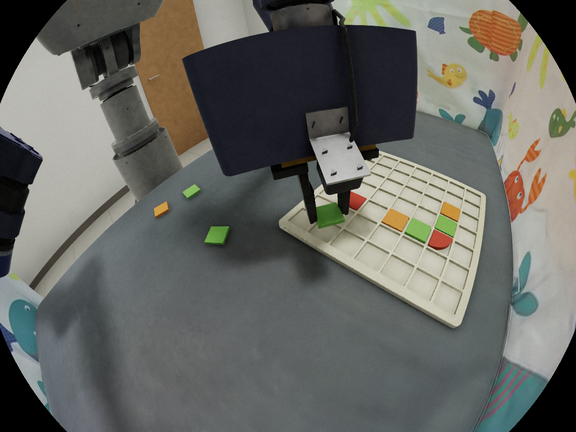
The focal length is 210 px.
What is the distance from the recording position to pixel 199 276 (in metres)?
0.215

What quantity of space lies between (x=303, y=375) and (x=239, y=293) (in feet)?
0.326

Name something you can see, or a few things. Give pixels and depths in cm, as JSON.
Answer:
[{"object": "green square tile", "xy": [336, 217], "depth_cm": 19.7}, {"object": "orange square tile", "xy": [398, 222], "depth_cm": 21.8}, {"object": "grid board", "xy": [434, 280], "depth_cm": 16.7}, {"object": "red rounded tile", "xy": [437, 242], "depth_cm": 19.0}]

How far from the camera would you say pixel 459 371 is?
10.3 centimetres

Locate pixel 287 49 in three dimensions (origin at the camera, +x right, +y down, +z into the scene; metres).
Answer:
(0.000, -0.089, 0.090)

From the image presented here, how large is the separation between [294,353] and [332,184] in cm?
13.6

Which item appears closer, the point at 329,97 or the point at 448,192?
the point at 329,97

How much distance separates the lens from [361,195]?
26.1 cm

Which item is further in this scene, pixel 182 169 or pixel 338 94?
pixel 182 169

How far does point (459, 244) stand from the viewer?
0.608 ft

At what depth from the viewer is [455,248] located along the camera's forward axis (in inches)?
7.29

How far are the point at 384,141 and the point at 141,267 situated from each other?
0.309 meters

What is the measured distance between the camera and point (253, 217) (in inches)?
10.61

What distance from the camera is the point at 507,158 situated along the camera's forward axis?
24.1 cm

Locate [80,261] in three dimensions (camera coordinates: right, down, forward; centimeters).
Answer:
(-38.2, 8.4, 25.4)

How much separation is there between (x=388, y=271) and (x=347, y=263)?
4.2 centimetres

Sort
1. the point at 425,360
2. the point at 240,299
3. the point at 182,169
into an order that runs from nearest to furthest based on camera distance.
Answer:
1. the point at 425,360
2. the point at 240,299
3. the point at 182,169

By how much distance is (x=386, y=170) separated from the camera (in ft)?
0.975
